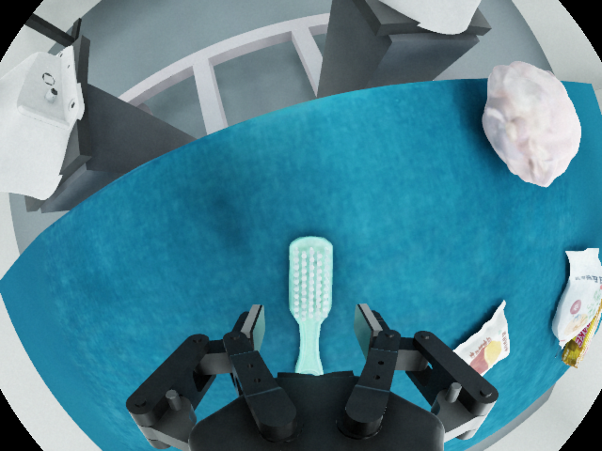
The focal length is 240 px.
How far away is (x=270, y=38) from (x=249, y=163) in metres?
0.772

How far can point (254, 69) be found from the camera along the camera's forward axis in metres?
0.839

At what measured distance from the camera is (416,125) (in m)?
0.183

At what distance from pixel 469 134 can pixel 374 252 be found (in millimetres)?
156

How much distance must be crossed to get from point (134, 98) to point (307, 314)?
0.983m

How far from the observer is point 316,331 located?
19.6 centimetres

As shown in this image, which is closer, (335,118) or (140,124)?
(335,118)

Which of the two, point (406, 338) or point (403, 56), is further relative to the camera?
point (403, 56)

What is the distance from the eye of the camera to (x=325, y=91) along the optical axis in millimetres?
492

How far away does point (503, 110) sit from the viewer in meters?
0.123

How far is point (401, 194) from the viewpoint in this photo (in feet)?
0.624

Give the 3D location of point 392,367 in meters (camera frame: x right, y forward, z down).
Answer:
(0.035, 0.074, 0.054)

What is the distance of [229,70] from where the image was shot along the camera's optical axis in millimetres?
838

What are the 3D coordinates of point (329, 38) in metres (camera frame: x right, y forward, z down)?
(0.049, 0.313, -0.321)

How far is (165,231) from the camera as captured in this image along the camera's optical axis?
194 mm

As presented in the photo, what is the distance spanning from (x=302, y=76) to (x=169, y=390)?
103.7 cm

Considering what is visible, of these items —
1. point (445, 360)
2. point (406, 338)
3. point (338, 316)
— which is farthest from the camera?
point (338, 316)
